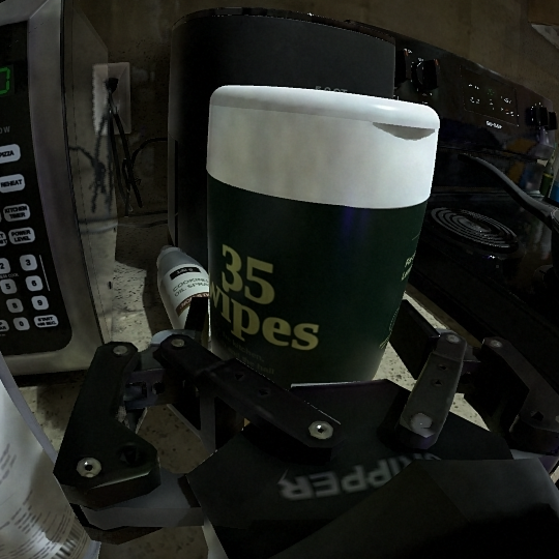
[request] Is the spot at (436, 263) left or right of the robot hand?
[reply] right
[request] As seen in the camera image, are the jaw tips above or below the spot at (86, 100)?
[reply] below
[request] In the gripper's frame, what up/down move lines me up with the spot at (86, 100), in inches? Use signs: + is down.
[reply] -4.7
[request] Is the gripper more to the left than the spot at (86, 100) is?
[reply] no
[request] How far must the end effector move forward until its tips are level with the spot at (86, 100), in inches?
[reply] 4.2
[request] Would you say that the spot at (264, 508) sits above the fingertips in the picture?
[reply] no
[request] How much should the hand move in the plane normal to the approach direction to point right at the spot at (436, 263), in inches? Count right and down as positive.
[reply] (7.9, 1.7)
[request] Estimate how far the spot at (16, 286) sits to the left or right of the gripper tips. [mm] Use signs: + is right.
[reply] -171
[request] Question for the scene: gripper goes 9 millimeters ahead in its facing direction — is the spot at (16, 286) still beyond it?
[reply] yes
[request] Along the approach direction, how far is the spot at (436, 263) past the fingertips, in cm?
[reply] 18.7
